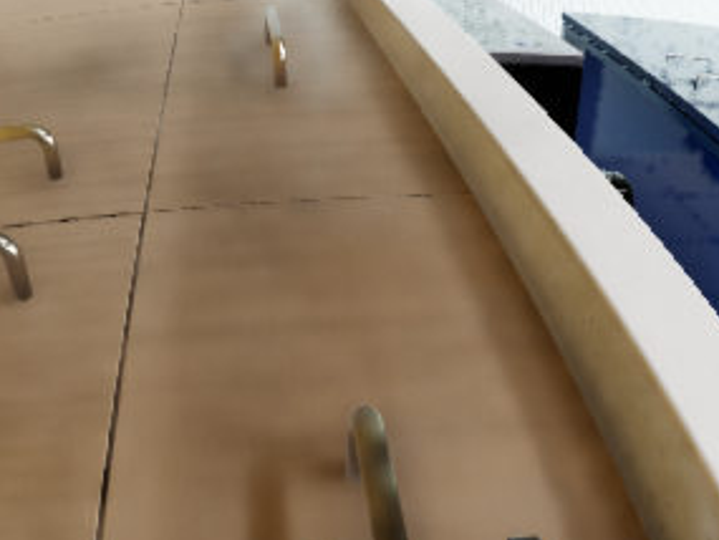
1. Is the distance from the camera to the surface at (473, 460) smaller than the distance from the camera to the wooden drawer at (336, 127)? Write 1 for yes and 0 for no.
1
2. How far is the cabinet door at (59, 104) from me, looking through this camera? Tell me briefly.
The cabinet door at (59, 104) sits about 47.8 centimetres away.
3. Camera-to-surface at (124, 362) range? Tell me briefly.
Approximately 25.8 centimetres.
